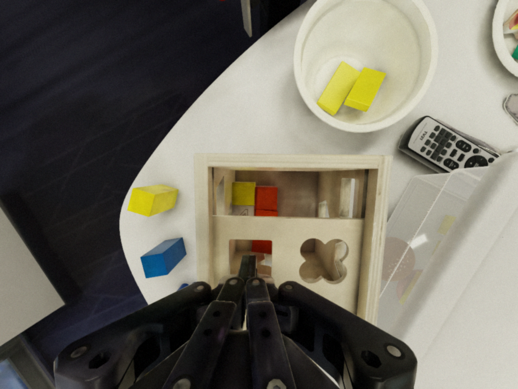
From the image, the width of the blue block near x=154, y=265 is estimated at 2.5 inches.
For the red cube near x=263, y=192, the width is 1.1 inches.
The real-world width of the yellow cube near x=241, y=191 is close to 1.1 inches.
